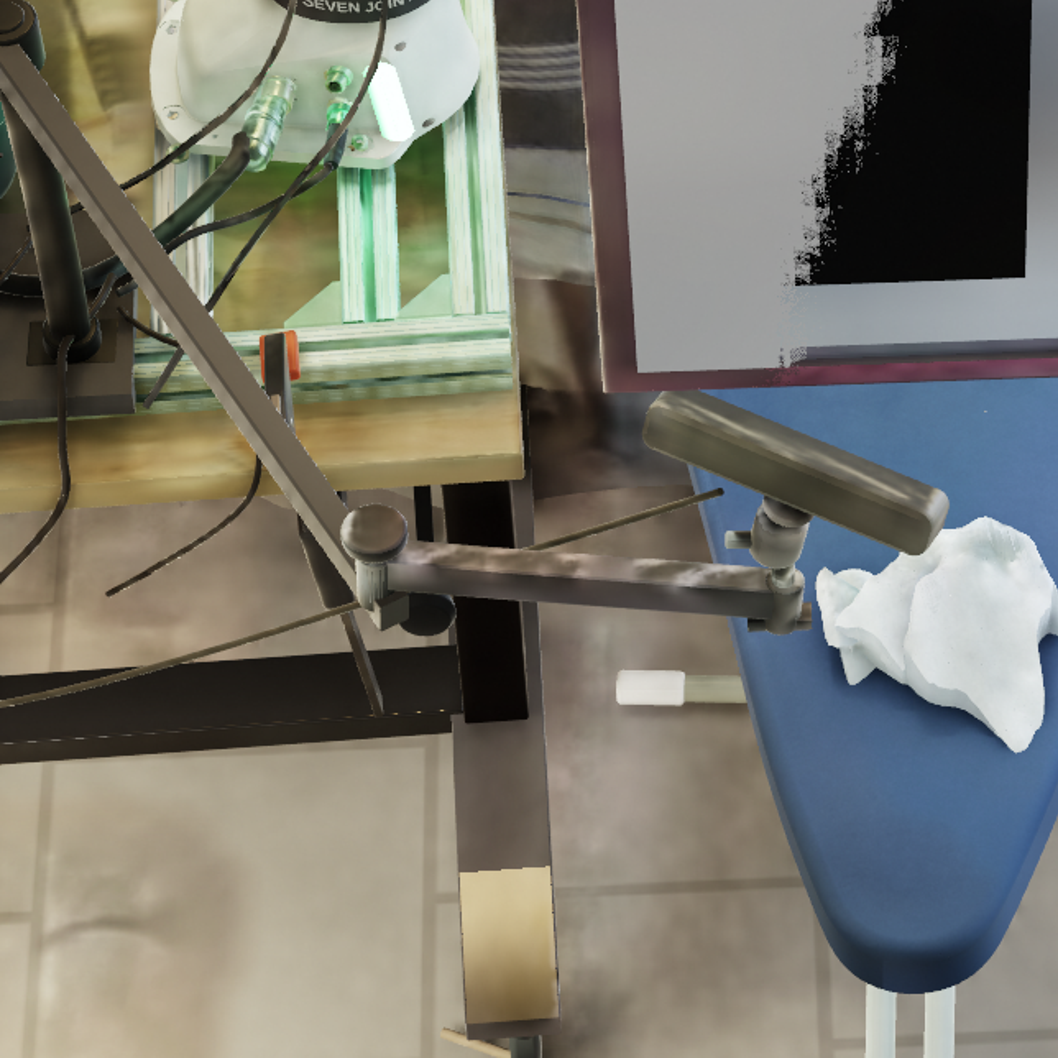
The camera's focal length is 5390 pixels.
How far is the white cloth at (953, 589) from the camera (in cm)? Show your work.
Real size ≈ 11.5 cm
Edge pixels: (913, 689), (984, 516)
Size in pixels = sqrt((984 - 913)^2 + (689 - 516)^2) = 187 px
Depth = focal length * real size / size in pixels = 5390 * 11.5 / 187 = 331.5 cm
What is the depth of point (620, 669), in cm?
443.0
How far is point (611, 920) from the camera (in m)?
4.27
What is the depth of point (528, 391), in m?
4.45
